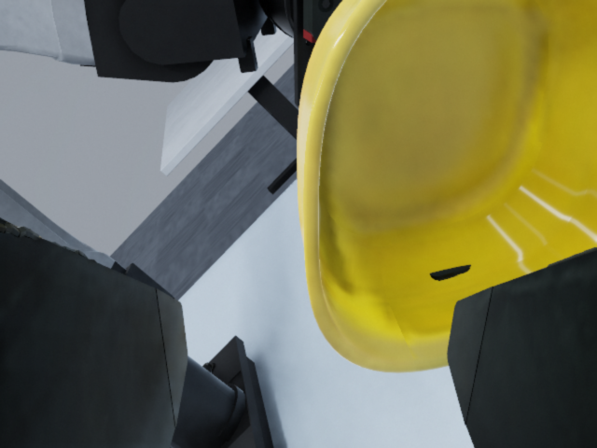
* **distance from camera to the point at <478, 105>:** 164 mm
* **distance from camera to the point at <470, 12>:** 150 mm
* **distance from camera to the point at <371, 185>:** 164 mm
